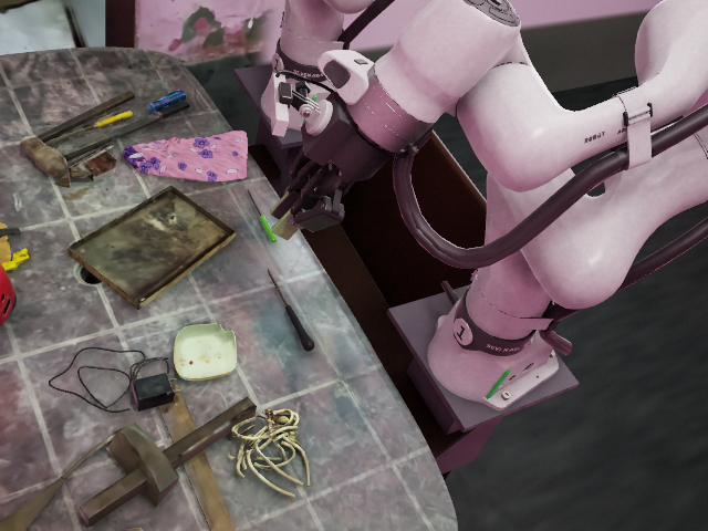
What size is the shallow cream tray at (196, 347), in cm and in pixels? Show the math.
True size ≈ 9.2 cm
Opposite edges: (173, 351), (236, 351)
Size in the image = 236 - 173 = 63 px
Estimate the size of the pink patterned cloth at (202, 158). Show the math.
True size ≈ 21.2 cm
Opposite edges: (132, 166), (246, 154)
Size in the image = sqrt((246 - 132)^2 + (166 - 154)^2) = 115 px
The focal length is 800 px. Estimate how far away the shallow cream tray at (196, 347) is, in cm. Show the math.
Depth = focal length * true size / size in the image = 800 * 9.2 / 63 = 116.8 cm
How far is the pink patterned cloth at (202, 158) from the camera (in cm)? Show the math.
Depth = focal length * true size / size in the image = 800 * 21.2 / 115 = 147.5 cm
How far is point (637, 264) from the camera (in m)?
1.059
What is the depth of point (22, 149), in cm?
138.2
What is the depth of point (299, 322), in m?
1.270
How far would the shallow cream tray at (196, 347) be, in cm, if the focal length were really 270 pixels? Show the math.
Depth = focal length * true size / size in the image = 270 * 9.2 / 63 = 39.4 cm
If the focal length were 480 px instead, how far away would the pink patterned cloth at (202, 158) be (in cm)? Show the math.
Depth = focal length * true size / size in the image = 480 * 21.2 / 115 = 88.5 cm
